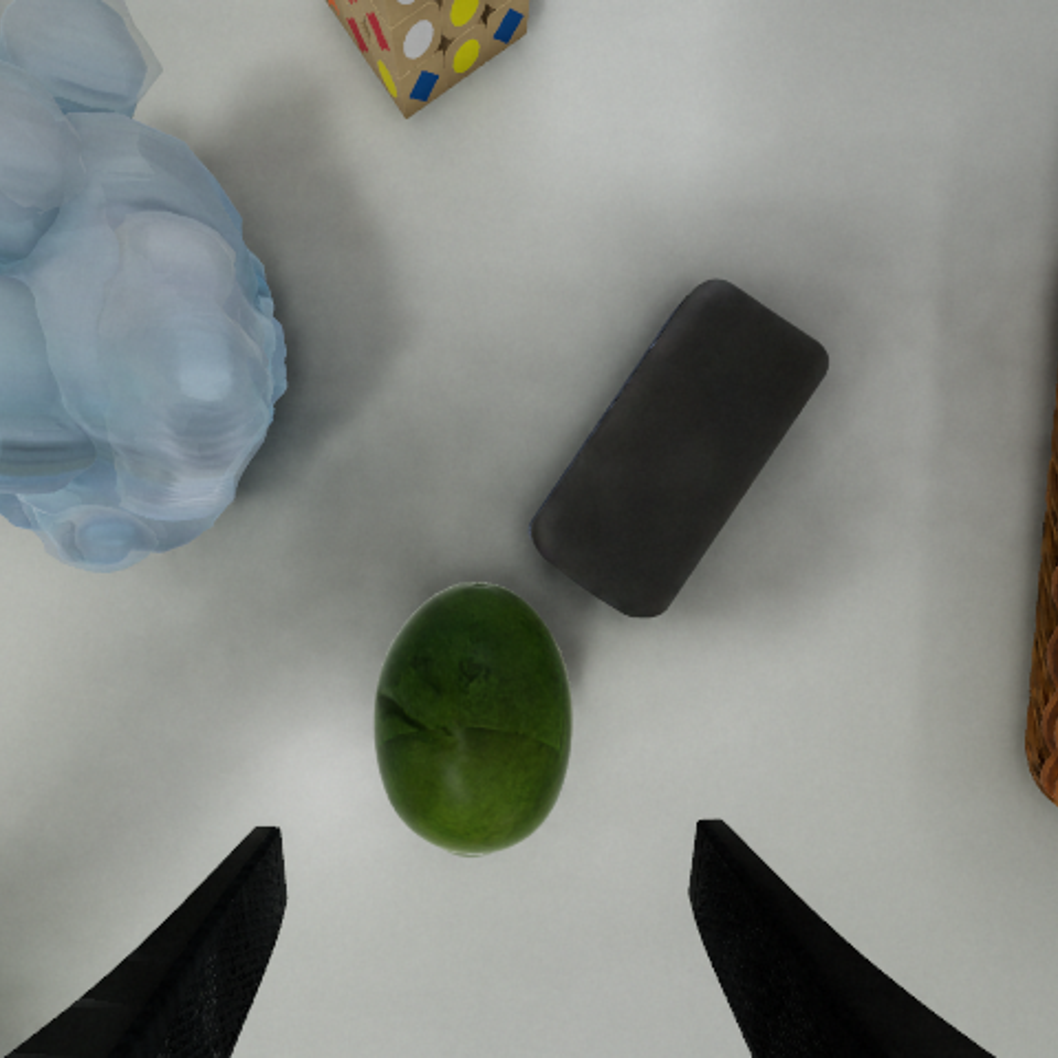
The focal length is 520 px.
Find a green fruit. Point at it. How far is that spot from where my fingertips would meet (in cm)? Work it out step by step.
Where the fingertips would meet: at (489, 854), depth ≈ 11.8 cm
Green fruit: at (474, 754), depth ≈ 14.1 cm
Ahead = object depth - fingertip depth = 14.1 - 11.8 = 2.3 cm
Right of the fingertips ≈ -0.4 cm
Down from the fingertips ≈ -1.3 cm
Distance = √(ahead² + right² + down²) = √(2.3² + (-0.4)² + (-1.3)²) = 2.7 cm
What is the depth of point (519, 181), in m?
0.199
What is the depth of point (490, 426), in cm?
20.2
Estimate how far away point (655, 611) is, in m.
0.178
